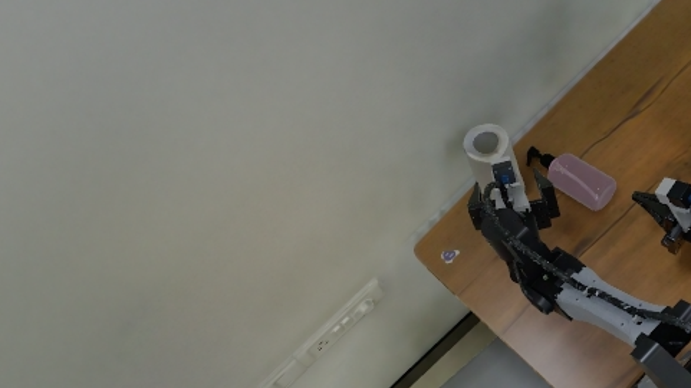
Need depth of the pink bottle at pixel column 581, row 184 from the camera. Write numbers in words.
Answer:
one hundred forty-eight centimetres
Depth of point column 569, row 112 from the viewer? Write numbers in words.
Answer:
one hundred sixty-one centimetres
Of point column 526, row 381 and point column 670, row 188, which one is farther from the camera?
Answer:
point column 526, row 381
What's the depth of point column 594, row 122 in this frame? Write numbers in words.
Answer:
one hundred fifty-nine centimetres
What depth would a depth sensor at the camera report for point column 436, row 265? Write numbers in words.
Answer:
one hundred fifty-seven centimetres
